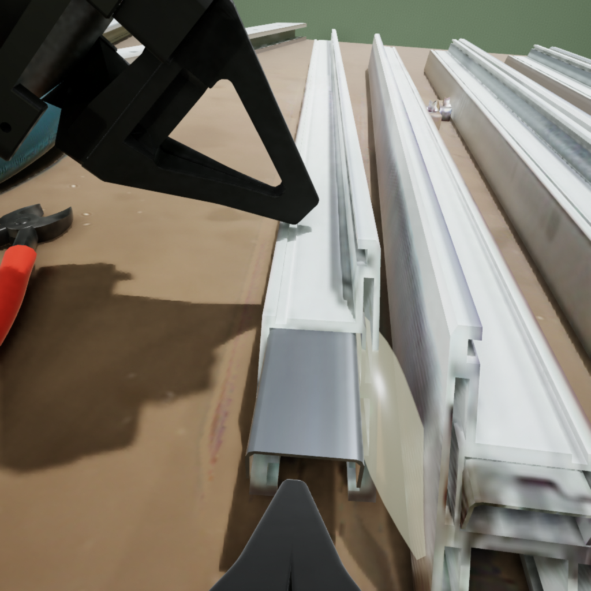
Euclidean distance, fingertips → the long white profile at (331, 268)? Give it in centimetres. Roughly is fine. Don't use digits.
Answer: nine centimetres
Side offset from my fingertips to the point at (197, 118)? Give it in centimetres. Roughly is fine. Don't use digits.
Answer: eleven centimetres to the left
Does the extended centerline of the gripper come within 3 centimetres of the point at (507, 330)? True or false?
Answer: false
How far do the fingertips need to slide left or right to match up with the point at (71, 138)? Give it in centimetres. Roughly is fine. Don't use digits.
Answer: seven centimetres to the left
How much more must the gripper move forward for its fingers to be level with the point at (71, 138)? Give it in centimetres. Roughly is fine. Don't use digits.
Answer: seven centimetres
